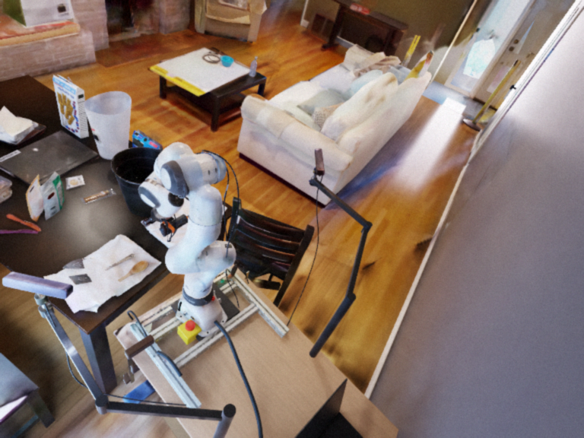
Operator: Report the depth value at the white towel at pixel (x=106, y=284). I need it in meters. Leave out the unit.
Robot: 1.54
Operator: Report the depth value at the green snack pouch at pixel (x=50, y=192). I need it in meters. Leave out the unit.
Robot: 1.65
Operator: Report the depth value at the food carton at pixel (x=69, y=112). I need it in meters. Leave out the unit.
Robot: 2.08
Operator: Report the depth value at the napkin tray at pixel (x=36, y=130). I need it in meters. Leave out the unit.
Robot: 2.11
Operator: Report the depth value at the white translucent bin at pixel (x=106, y=128). I need it in meters. Leave out the unit.
Robot: 1.92
